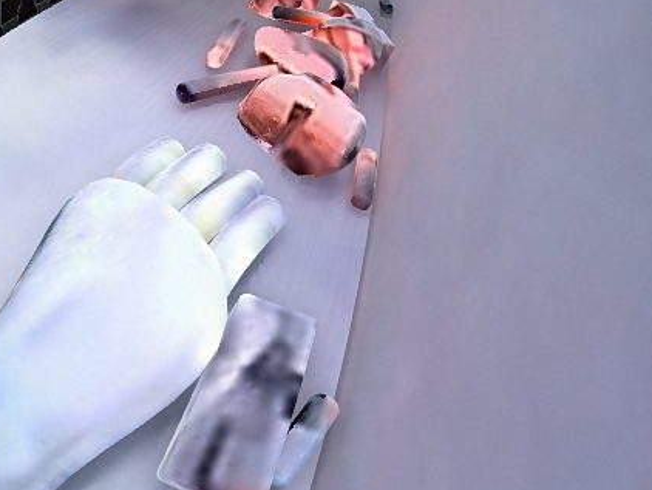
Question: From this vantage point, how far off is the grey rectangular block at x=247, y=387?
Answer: About 141mm

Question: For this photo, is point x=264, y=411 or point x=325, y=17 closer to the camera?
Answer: Point x=264, y=411

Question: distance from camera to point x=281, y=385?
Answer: About 147mm

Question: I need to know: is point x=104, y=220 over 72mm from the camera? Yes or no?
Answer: Yes

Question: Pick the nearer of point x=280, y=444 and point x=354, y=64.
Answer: Point x=280, y=444

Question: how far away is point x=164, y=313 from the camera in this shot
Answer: About 123mm

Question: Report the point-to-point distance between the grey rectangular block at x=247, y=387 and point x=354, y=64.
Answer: About 257mm

